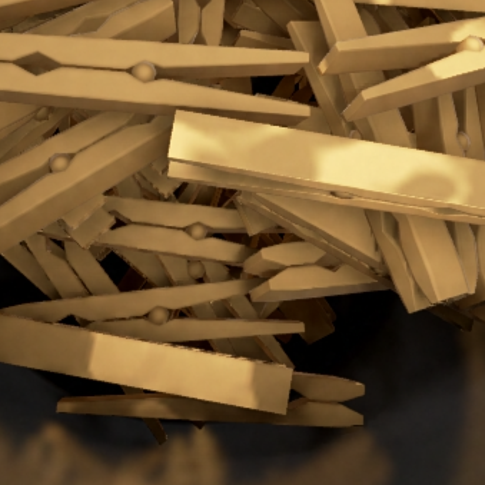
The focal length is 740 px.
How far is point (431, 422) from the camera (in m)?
0.168
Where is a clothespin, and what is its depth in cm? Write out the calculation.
Position in the image: (139, 83)
Edges: (121, 111), (126, 40)
Apparent size = √((126 - 121)² + (111 - 40)²) = 71 px
Real size ≈ 1.5 cm
Depth = focal length × real size / apparent size = 740 × 1.5 / 71 = 15.6 cm
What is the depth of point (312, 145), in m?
0.153
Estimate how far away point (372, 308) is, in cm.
29.0
